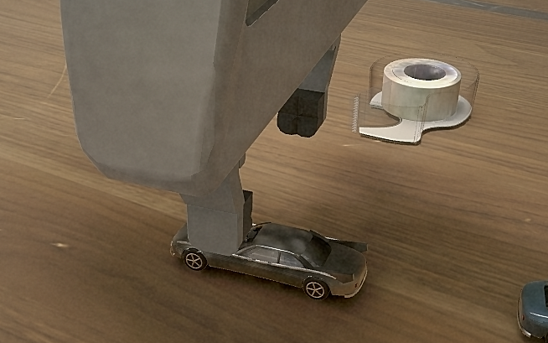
Between the point at x=206, y=89 and the point at x=41, y=227, which is further from where the shot was taken?
Answer:
The point at x=41, y=227
Would you say the point at x=84, y=95 sits under 10 inches away from the camera?
Answer:
Yes
whether the point at x=505, y=106 is farther from the viewer than the dark silver toy car near x=340, y=271
Answer:
Yes
